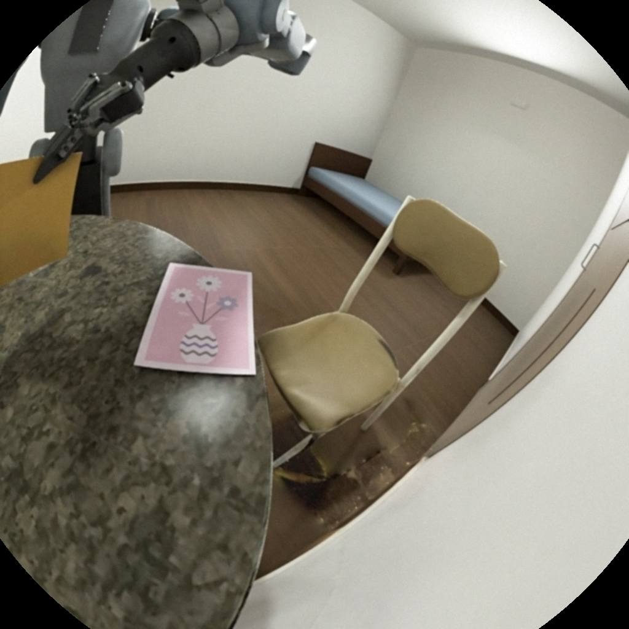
In three-dimensional space, how far apart are the pink flower card at pixel (186,308) and pixel (231,432)?
Answer: around 16.5 cm
Let me know the depth of the pink flower card at pixel (186,308).
Answer: around 30.1 cm
Pixel (242,500) is less than 7 cm from camera, true? (Y/N)
Answer: N
Give me the depth of the chair at pixel (329,347).
Answer: around 77.2 cm
Pixel (155,79) is how far from the camera?
Answer: around 15.1 cm
depth from camera for pixel (66,190)
Answer: around 16.6 cm
Compute the depth of pixel (298,509) in camera coordinates.
Answer: around 76.0 cm
